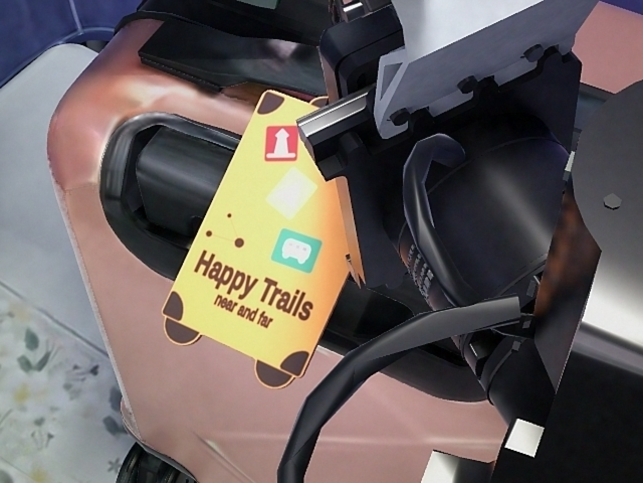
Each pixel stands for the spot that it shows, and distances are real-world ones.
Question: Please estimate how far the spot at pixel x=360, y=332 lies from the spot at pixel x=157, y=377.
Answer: 18.5 centimetres

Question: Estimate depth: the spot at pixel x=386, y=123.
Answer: 28.2 centimetres

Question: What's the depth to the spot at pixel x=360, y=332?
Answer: 46.6 centimetres

